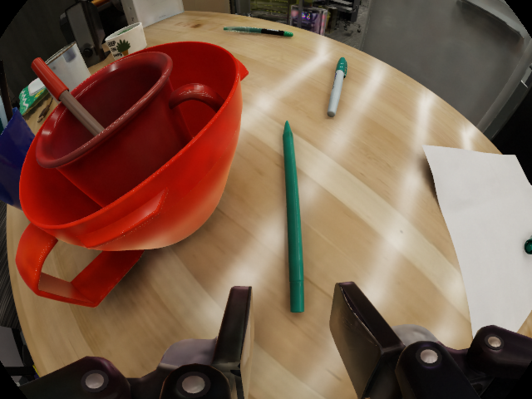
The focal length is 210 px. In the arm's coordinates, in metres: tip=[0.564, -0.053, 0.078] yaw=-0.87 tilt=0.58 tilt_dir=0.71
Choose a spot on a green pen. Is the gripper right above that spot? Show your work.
Green pen: pixel (291, 204)
Spot straight below the gripper: (282, 307)
Offset right in the picture ≈ 0.006 m
Offset up in the picture ≈ 0.062 m
Picture right, in the arm's axes = (cos(yaw), sin(yaw)) = (cos(-0.87), sin(-0.87)) = (0.645, -0.764)
Picture up, in the arm's axes = (-sin(yaw), cos(yaw)) = (0.764, 0.645)
Move = offset right × picture right + offset up × picture up = 0.006 × (0.645, -0.764) + 0.062 × (0.764, 0.645) = (0.051, 0.035) m
Target = tip + move = (0.564, -0.053) + (0.051, 0.035) = (0.615, -0.018) m
Length of the move = √(0.051² + 0.035²) = 0.062 m
Lined up (within 0.02 m)? 0.062 ≥ 0.02, so no
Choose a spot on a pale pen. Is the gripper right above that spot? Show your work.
Pale pen: pixel (332, 113)
Spot straight below the gripper: (282, 307)
Offset right in the picture ≈ 0.051 m
Offset up in the picture ≈ 0.156 m
Picture right, in the arm's axes = (cos(yaw), sin(yaw)) = (cos(-0.87), sin(-0.87)) = (0.645, -0.764)
Picture up, in the arm's axes = (-sin(yaw), cos(yaw)) = (0.764, 0.645)
Move = offset right × picture right + offset up × picture up = 0.051 × (0.645, -0.764) + 0.156 × (0.764, 0.645) = (0.152, 0.062) m
Target = tip + move = (0.564, -0.053) + (0.152, 0.062) = (0.716, 0.009) m
Length of the move = √(0.152² + 0.062²) = 0.164 m
Lined up (within 0.02 m)? 0.164 ≥ 0.02, so no
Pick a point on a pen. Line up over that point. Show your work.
Pen: pixel (71, 106)
Spot straight below the gripper: (282, 307)
Offset right in the picture ≈ -0.126 m
Offset up in the picture ≈ 0.089 m
Picture right, in the arm's axes = (cos(yaw), sin(yaw)) = (cos(-0.87), sin(-0.87)) = (0.645, -0.764)
Picture up, in the arm's axes = (-sin(yaw), cos(yaw)) = (0.764, 0.645)
Move = offset right × picture right + offset up × picture up = -0.126 × (0.645, -0.764) + 0.089 × (0.764, 0.645) = (-0.013, 0.154) m
Target = tip + move = (0.564, -0.053) + (-0.013, 0.154) = (0.551, 0.101) m
Length of the move = √((-0.013)² + 0.154²) = 0.155 m
Lined up before moving (within 0.02 m)? 0.155 ≥ 0.02, so no
